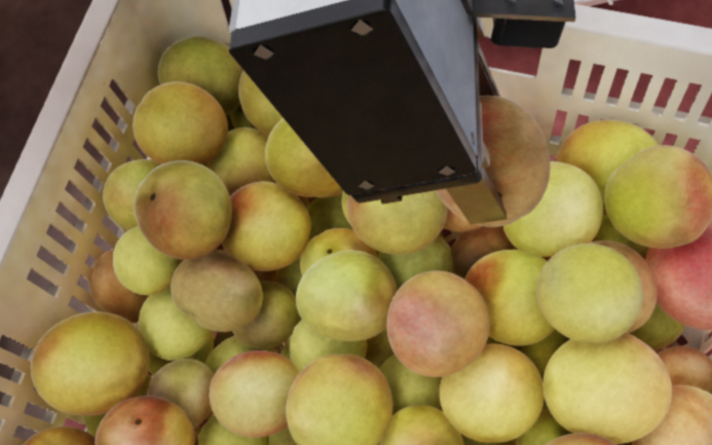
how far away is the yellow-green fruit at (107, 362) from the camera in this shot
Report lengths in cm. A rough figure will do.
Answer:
45cm
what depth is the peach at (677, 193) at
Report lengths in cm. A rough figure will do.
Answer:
42cm
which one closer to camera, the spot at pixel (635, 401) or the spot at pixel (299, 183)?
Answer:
the spot at pixel (635, 401)
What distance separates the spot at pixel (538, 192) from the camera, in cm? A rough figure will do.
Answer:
36cm
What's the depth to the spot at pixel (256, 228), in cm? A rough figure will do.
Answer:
47cm
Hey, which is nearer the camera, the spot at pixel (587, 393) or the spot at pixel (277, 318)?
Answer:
the spot at pixel (587, 393)
